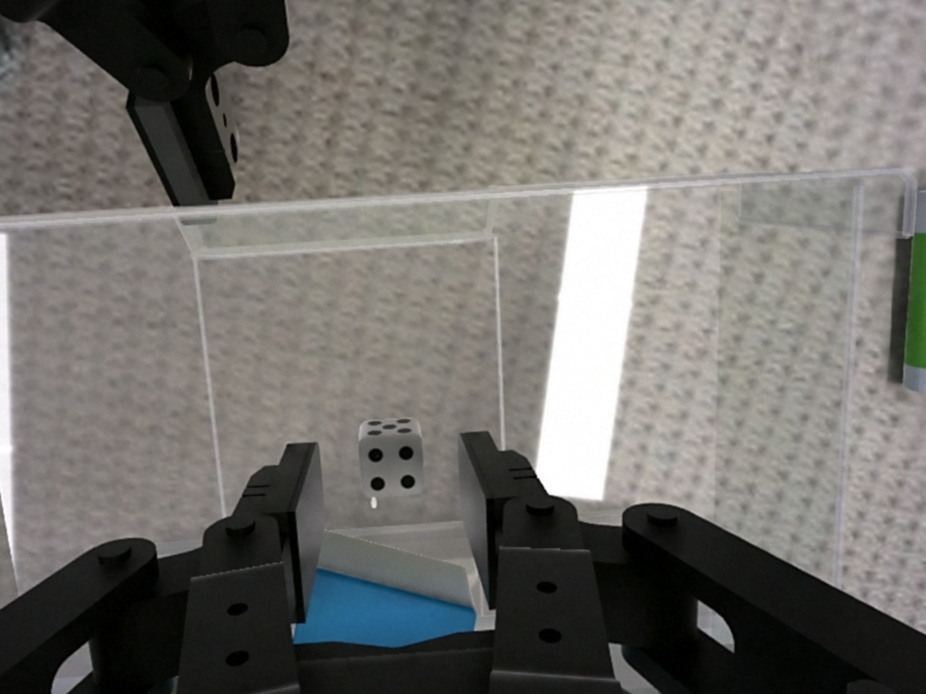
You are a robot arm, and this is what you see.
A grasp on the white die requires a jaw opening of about 1.6 centimetres.
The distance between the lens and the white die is 16.1 centimetres.
